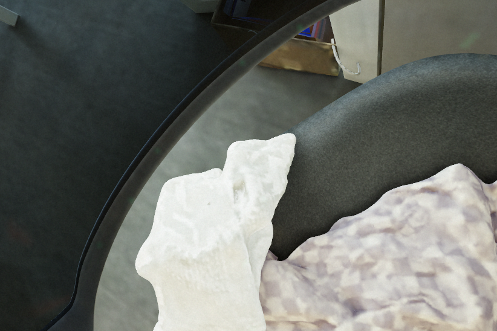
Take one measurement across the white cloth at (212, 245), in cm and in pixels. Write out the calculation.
Real size ≈ 11.9 cm
Edge pixels: (149, 235), (266, 254)
Size in pixels = √((266 − 149)² + (254 − 235)²) = 119 px
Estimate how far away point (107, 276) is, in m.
1.38
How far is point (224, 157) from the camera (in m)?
1.22
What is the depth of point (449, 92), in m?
0.32
